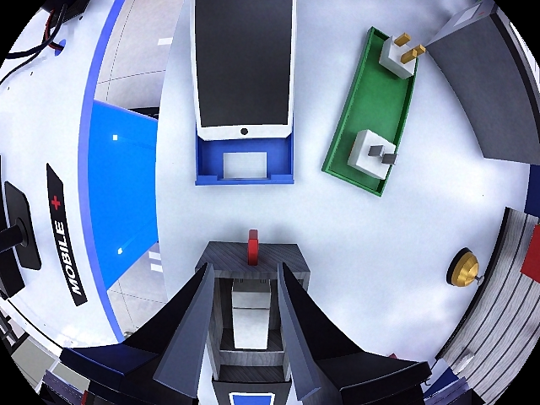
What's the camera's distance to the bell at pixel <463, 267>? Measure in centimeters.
16.1 cm
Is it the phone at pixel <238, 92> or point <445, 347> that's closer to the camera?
the phone at pixel <238, 92>
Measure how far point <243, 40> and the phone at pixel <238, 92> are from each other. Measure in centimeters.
3.1 cm
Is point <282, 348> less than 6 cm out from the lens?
no
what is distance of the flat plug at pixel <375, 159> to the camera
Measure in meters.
0.122 m
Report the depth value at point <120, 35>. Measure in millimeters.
645 mm
